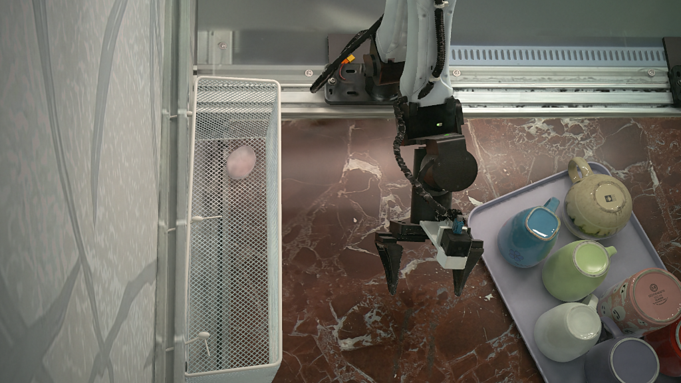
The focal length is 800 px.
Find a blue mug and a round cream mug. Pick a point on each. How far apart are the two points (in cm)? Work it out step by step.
Blue mug: pixel (514, 245), depth ≈ 122.4 cm
Round cream mug: pixel (606, 199), depth ≈ 123.0 cm
Offset across the image ≈ 15.9 cm
Depth offset = 123.0 - 122.4 = 0.6 cm
Straight-line distance = sqrt(offset across the image^2 + depth offset^2) = sqrt(15.9^2 + 0.6^2) = 15.9 cm
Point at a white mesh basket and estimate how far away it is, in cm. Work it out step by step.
Position in the image: (275, 210)
Edge pixels: (186, 229), (281, 229)
Size in the image = 281 - 186 = 95 px
True size ≈ 10.3 cm
Depth = focal length * true size / size in the image = 800 * 10.3 / 95 = 86.7 cm
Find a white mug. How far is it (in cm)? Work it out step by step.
Position in the image: (560, 340)
Edge pixels: (561, 304), (579, 356)
Size in the image = sqrt((579 - 561)^2 + (356 - 304)^2) = 55 px
True size ≈ 8.0 cm
Depth = focal length * true size / size in the image = 800 * 8.0 / 55 = 116.4 cm
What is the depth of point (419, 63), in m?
1.036
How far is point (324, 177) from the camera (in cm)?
130.1
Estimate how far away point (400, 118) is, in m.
1.074
